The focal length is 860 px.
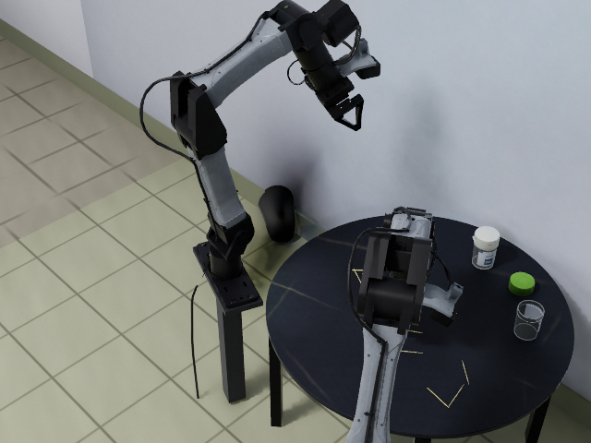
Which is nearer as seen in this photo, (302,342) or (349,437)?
(349,437)

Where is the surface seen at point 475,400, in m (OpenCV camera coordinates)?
(0.320, 0.319, 1.533)

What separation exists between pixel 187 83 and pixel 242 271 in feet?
1.449

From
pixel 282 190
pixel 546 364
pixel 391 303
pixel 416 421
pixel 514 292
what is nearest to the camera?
pixel 391 303

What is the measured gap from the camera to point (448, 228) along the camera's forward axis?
189.4 centimetres

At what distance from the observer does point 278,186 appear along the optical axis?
244.0 cm

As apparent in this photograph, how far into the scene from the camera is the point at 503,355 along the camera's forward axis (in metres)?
1.611

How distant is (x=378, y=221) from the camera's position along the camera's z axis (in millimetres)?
1913

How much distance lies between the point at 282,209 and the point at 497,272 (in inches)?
28.57

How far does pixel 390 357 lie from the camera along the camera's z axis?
1233 millimetres

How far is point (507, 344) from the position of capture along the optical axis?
163.2 cm

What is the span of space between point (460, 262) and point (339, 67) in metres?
0.497

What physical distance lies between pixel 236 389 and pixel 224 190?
1.907ft

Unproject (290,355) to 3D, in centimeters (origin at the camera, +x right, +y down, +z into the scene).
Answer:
(-1.0, 25.3, 161.5)

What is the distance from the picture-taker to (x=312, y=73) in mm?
1581

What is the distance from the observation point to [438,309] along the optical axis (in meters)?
1.534

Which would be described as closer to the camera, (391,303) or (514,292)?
(391,303)
